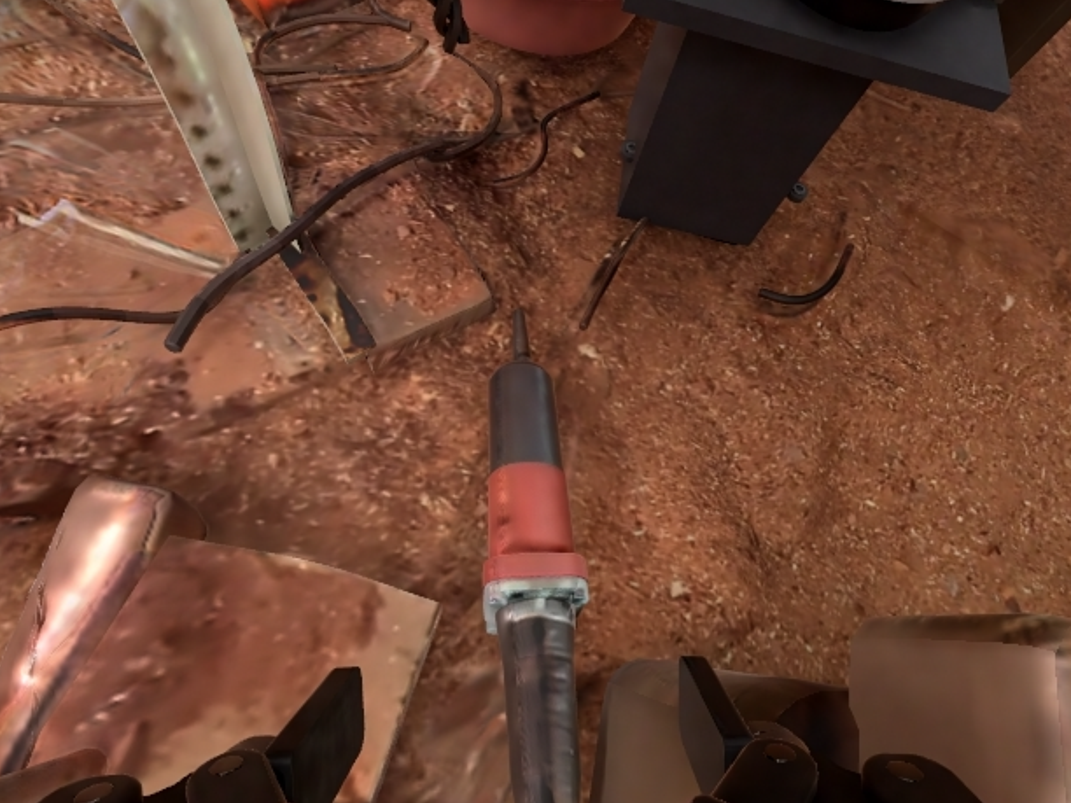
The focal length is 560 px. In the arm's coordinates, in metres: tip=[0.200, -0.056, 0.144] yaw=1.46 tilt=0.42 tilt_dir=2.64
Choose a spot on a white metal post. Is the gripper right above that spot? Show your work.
White metal post: pixel (175, 44)
Where the gripper would land: (486, 649)
Offset right in the image ≈ -0.162 m
Offset up in the image ≈ 0.292 m
Image right, in the arm's axes = (cos(yaw), sin(yaw)) = (cos(1.46), sin(1.46)) = (0.111, 0.994)
Image up, in the arm's axes = (-sin(yaw), cos(yaw)) = (-0.994, 0.111)
Move = offset right × image right + offset up × image up = -0.162 × (0.111, 0.994) + 0.292 × (-0.994, 0.111) = (-0.308, -0.129) m
Goal = tip + move = (0.200, -0.056) + (-0.308, -0.129) = (-0.108, -0.185) m
Distance to move = √((-0.308)² + (-0.129)²) = 0.334 m
Lined up (within 0.02 m)? 0.334 ≥ 0.02, so no
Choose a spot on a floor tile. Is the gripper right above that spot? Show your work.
Floor tile: pixel (406, 233)
Where the gripper would land: (486, 649)
Offset right in the image ≈ -0.068 m
Offset up in the image ≈ 0.324 m
Image right, in the arm's axes = (cos(yaw), sin(yaw)) = (cos(1.46), sin(1.46)) = (0.111, 0.994)
Image up, in the arm's axes = (-sin(yaw), cos(yaw)) = (-0.994, 0.111)
Move = offset right × image right + offset up × image up = -0.068 × (0.111, 0.994) + 0.324 × (-0.994, 0.111) = (-0.330, -0.032) m
Goal = tip + move = (0.200, -0.056) + (-0.330, -0.032) = (-0.130, -0.088) m
Distance to move = √((-0.330)² + (-0.032)²) = 0.332 m
Lined up (within 0.02 m)? 0.332 ≥ 0.02, so no
